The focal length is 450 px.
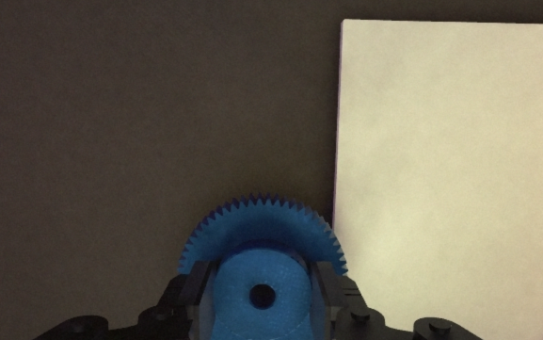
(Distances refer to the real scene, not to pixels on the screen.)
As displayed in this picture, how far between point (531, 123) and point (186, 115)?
0.136 m

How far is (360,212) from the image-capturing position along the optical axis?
0.180 metres

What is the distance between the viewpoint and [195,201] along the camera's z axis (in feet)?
0.608

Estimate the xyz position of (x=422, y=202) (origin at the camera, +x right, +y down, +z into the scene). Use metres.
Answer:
(0.061, 0.013, 0.180)

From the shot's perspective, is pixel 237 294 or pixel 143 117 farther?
pixel 143 117

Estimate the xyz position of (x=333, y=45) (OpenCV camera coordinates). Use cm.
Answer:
(2.5, -4.9, 17.6)

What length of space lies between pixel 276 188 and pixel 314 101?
0.128 feet

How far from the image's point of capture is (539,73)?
0.564 feet

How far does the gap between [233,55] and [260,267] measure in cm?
8.3

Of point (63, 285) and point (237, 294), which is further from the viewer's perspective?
point (63, 285)

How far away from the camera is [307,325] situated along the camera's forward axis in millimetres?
164

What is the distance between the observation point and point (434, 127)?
17.5cm

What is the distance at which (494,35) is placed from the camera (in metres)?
0.169

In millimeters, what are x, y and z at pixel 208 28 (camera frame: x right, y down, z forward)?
(-25, -55, 174)

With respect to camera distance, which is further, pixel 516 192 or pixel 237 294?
pixel 516 192

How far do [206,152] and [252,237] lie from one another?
0.044 meters

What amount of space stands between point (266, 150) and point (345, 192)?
0.036 metres

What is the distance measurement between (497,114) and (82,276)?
182 millimetres

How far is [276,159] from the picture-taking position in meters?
0.183

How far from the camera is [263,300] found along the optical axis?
0.157 m

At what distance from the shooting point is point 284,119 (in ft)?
0.592
